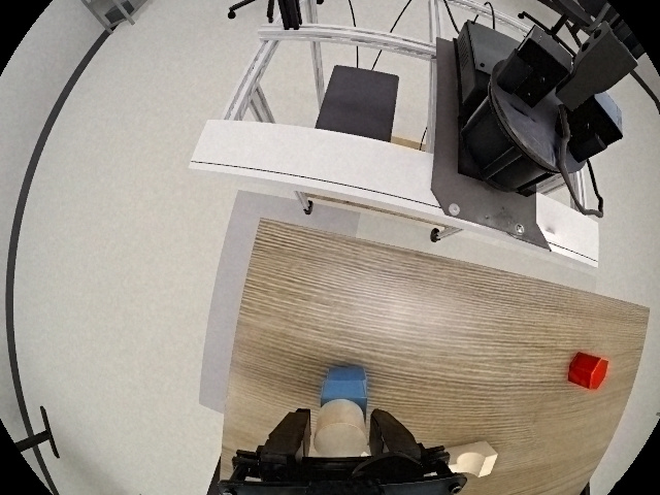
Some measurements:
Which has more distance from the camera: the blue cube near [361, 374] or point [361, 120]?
point [361, 120]
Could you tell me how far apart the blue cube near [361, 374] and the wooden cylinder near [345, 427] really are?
about 71 mm
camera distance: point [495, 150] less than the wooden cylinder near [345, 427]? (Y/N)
N
